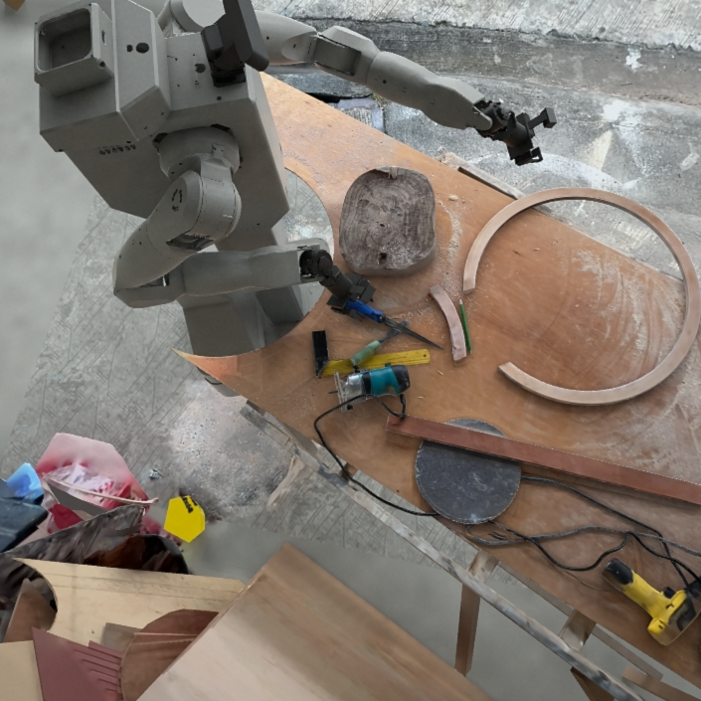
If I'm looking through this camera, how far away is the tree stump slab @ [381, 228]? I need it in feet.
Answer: 6.2
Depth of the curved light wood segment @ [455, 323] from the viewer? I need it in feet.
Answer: 6.0
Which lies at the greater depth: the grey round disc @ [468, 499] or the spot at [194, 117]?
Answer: grey round disc @ [468, 499]
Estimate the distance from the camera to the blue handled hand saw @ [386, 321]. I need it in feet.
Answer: 6.1
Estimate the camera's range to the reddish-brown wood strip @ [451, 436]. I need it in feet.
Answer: 5.7
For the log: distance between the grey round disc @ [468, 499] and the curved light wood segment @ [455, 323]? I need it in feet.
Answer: 1.5
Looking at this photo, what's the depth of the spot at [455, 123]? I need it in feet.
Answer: 5.4
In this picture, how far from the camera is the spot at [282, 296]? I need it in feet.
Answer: 7.4
